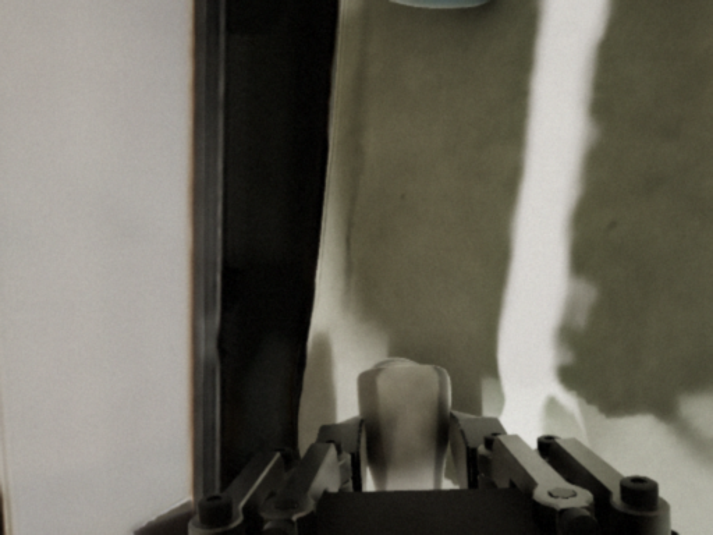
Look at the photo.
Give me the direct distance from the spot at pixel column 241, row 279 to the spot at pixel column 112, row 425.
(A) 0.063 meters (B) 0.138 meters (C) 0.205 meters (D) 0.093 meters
(D) 0.093 meters
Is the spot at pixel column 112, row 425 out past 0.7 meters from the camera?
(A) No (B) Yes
(A) No
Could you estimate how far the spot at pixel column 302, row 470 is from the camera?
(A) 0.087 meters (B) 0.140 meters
(B) 0.140 meters
